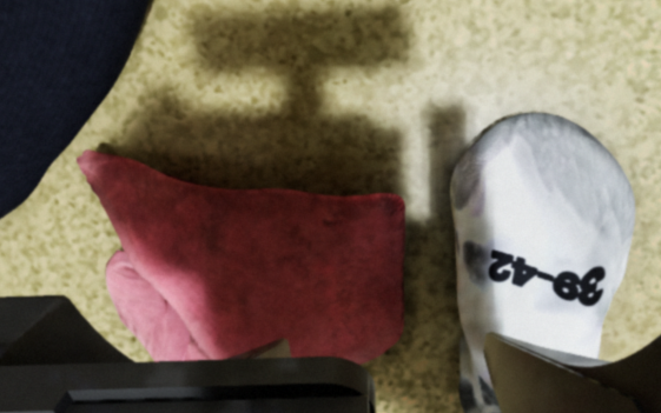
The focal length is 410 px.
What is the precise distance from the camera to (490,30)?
181 mm

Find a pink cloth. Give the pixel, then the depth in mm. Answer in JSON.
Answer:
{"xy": [259, 241], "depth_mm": 189}

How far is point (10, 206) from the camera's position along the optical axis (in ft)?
0.79

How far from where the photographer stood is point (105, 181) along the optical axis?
0.672 ft

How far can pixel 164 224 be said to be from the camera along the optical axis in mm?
196

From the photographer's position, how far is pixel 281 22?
19.9 cm

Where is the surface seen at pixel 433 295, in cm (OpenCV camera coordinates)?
(5.4, 4.7, 21.4)

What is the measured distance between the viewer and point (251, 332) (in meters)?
0.20

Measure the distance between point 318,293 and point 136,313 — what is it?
0.351 ft

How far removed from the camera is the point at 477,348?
18.8cm

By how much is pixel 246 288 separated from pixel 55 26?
14.2 cm

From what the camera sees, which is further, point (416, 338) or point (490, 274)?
point (416, 338)

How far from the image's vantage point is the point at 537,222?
167 millimetres

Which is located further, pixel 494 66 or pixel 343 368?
pixel 494 66

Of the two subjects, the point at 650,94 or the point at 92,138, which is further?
the point at 92,138

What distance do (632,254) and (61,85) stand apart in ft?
0.94

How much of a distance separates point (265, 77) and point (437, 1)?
0.295 ft

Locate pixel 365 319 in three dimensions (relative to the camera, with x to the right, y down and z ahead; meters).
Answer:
(0.018, 0.056, 0.208)
